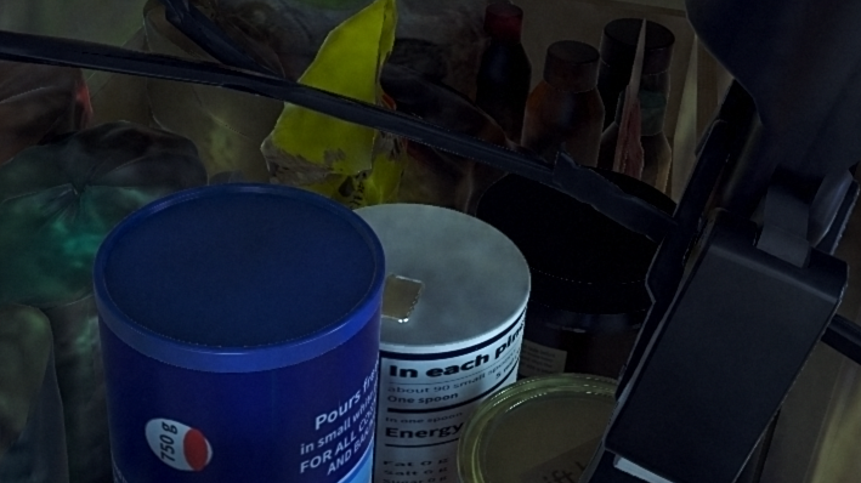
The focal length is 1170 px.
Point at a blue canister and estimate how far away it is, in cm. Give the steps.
Position in the image: (239, 422)
Edges: (105, 401), (376, 401)
Size in the image = 376 - 105 = 271 px
Real size ≈ 7.0 cm
Distance = focal length * real size / size in the image = 1170 * 7.0 / 271 = 30.2 cm
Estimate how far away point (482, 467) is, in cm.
34.0
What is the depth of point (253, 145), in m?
0.611
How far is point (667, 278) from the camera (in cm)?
26.0
